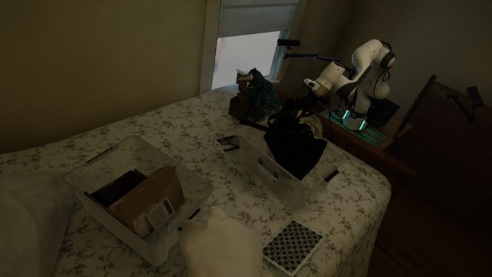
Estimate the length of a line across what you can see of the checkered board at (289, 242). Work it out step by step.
True size ≈ 20.0 cm
Edges: (277, 232), (308, 258)
Size in the image = √((308 - 277)² + (258 - 232)²) = 40 px
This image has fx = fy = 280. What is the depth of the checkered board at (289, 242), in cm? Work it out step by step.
Depth = focal length × true size / size in the image = 280 × 20.0 / 40 = 140.0 cm
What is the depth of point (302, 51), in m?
3.149
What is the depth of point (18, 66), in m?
1.468
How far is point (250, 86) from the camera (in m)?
2.102
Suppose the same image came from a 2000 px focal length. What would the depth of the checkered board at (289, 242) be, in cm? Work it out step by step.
Depth = focal length × true size / size in the image = 2000 × 20.0 / 40 = 1000.0 cm
